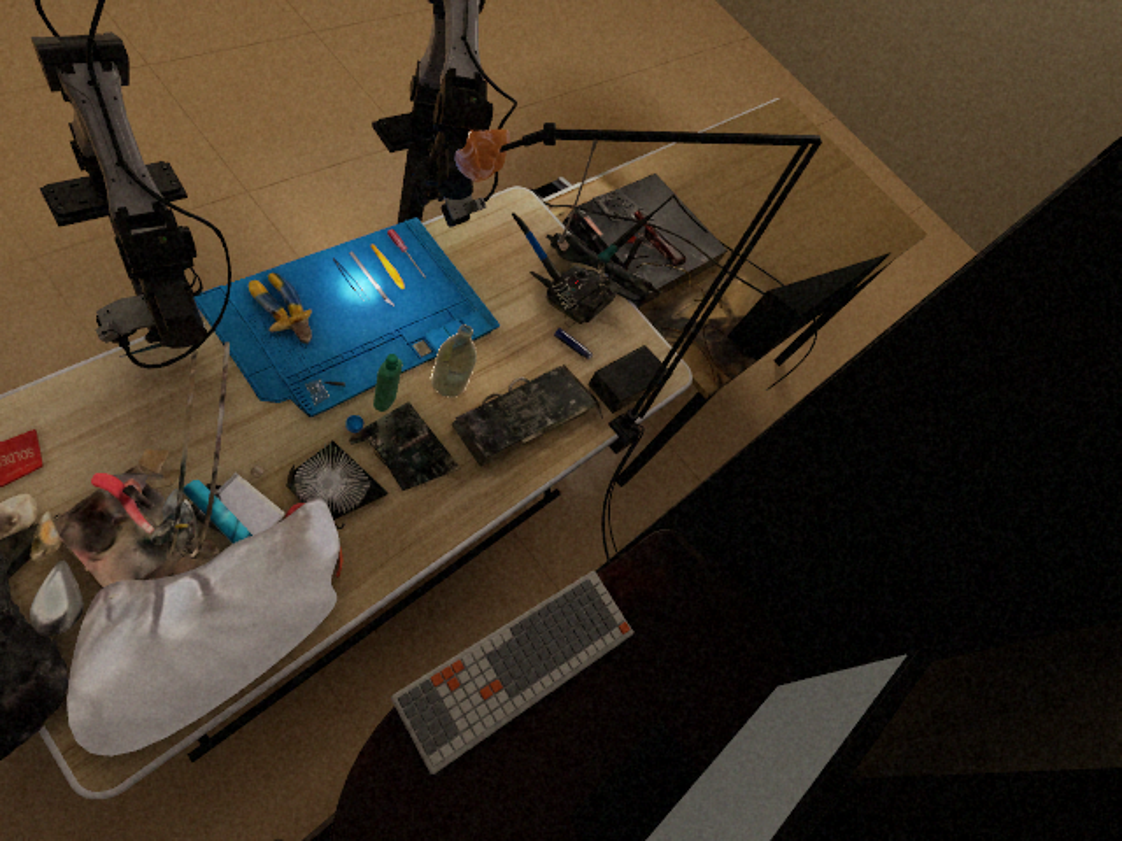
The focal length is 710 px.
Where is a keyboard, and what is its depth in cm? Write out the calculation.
Location: (553, 635)
Edges: (410, 736), (616, 606)
Span in pixels = √((616 - 410)² + (736 - 606)²) = 244 px
Real span ≈ 40.3 cm
Distance = focal length · real span / span in pixels = 710 · 40.3 / 244 = 117.3 cm
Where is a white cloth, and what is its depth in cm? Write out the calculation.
Location: (211, 619)
Edges: (180, 573), (231, 695)
Span in pixels = √((231 - 180)² + (695 - 573)²) = 132 px
Real span ≈ 17.6 cm
Distance = focal length · real span / span in pixels = 710 · 17.6 / 132 = 94.7 cm
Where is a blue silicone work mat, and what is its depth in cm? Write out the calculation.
Location: (349, 325)
Edges: (238, 366), (453, 264)
Span in pixels = √((453 - 238)² + (366 - 264)²) = 238 px
Real span ≈ 44.7 cm
Distance = focal length · real span / span in pixels = 710 · 44.7 / 238 = 133.3 cm
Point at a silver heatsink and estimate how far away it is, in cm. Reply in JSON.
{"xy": [340, 493], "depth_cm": 111.2}
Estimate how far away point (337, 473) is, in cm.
111.8
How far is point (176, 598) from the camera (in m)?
0.924
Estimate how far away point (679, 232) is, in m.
1.617
